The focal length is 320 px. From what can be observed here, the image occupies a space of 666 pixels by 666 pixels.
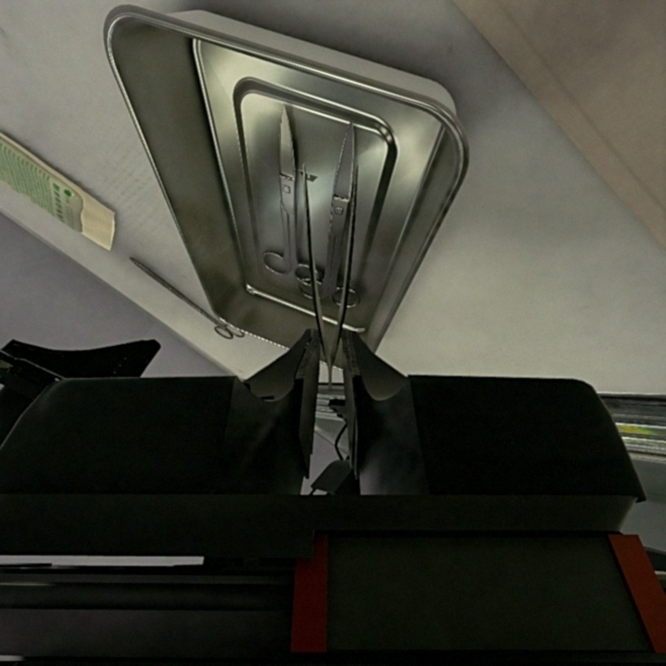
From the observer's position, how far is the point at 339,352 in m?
0.315

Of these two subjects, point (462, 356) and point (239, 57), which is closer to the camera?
point (239, 57)

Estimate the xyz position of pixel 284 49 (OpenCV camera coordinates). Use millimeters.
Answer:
(-19, -110, 125)

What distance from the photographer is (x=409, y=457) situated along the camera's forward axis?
0.037m

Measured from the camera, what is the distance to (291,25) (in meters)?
0.140

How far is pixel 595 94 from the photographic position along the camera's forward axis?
12.1 centimetres

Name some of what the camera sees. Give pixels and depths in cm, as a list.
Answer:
- silver tweezers [316, 305]: 11.7 cm
- long metal needle holder [185, 298]: 40.5 cm
- metal scissors [342, 208]: 19.6 cm

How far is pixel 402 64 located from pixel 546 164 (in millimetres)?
79

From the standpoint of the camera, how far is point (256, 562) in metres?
0.088

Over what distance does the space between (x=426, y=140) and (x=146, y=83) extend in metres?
0.135

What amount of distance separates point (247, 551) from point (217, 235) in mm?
258

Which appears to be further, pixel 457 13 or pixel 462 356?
pixel 462 356

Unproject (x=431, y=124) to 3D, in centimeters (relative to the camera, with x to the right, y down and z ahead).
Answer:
(4.6, -9.7, 14.9)

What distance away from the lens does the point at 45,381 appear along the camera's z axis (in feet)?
0.952

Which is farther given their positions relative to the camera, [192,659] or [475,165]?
[475,165]

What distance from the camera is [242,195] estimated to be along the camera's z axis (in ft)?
0.751

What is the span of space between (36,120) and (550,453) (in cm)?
37.2

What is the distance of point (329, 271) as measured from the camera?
0.247 metres
